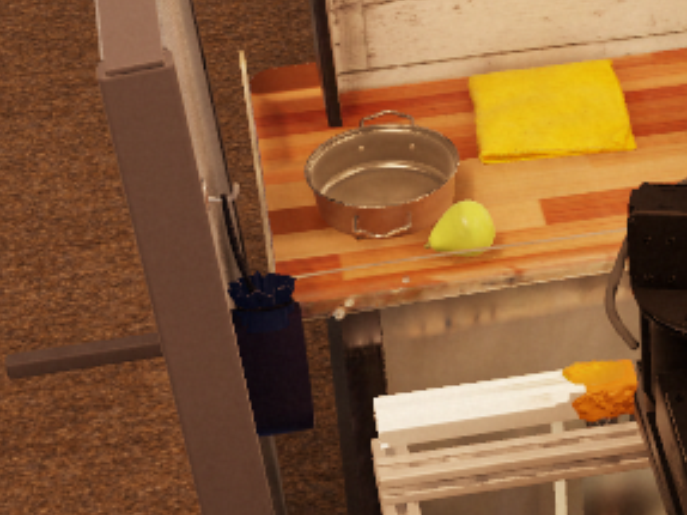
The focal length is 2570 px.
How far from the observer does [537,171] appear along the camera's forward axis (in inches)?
65.90

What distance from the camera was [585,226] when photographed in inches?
63.61

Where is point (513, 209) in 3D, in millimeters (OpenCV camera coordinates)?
(108, -30, 1639)

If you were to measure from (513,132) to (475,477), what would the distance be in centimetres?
33.5

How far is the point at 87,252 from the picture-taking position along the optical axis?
260.7 centimetres

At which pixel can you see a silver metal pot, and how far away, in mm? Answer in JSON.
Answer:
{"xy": [410, 195], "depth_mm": 1662}

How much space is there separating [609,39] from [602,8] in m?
0.03

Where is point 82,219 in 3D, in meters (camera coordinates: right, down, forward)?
(-0.267, -0.040, 2.660)

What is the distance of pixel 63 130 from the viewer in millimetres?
2811

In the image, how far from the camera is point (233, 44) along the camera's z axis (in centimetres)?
293.7

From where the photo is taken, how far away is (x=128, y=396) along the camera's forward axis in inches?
94.54

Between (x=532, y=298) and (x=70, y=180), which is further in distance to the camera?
(x=70, y=180)

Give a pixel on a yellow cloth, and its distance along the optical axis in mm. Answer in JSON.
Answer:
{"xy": [527, 116], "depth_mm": 1718}

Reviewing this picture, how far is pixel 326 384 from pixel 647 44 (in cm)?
69.7

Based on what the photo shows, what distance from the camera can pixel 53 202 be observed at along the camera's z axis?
2.69 m

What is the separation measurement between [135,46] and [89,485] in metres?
1.00

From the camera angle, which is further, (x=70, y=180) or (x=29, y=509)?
(x=70, y=180)

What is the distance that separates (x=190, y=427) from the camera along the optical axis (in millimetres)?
1467
